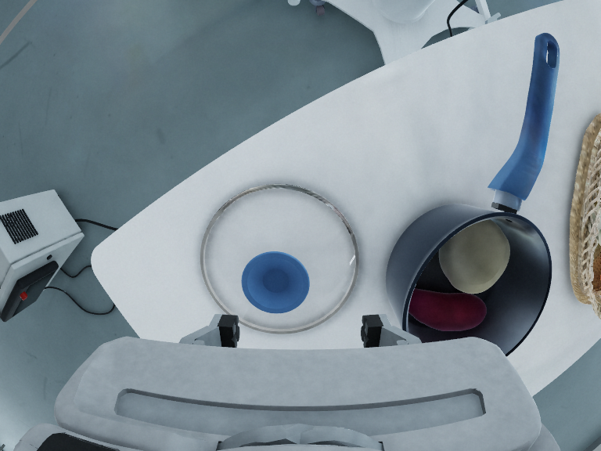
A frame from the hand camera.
<question>From where this photo was taken, how far away is the purple red sweet potato? Report lengths in millimeters. Leave out the unit.</question>
<answer>290</answer>
<question>How should I move — left/right, up/down — so the gripper aims at the glass lid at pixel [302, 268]? Report lengths in millimeters. Leave out the unit. Positive means right and down.</question>
<answer>2, -7</answer>
<question>So if I just push forward from here, do I pass within 40 mm of the spot at pixel [272, 286]? Answer yes or no.</question>
<answer>Yes.</answer>
<question>Shift the hand to face the spot at pixel [488, 133]: how much over and up or down? Report lengths in millimeters. Leave out the unit. Use signs: + is right and down.</question>
<answer>211, -137</answer>
<question>Lateral shift needed to align the end effector with the purple red sweet potato? Report lengths in millimeters. Leave out the unit. Count right as positive.</question>
<answer>173</answer>
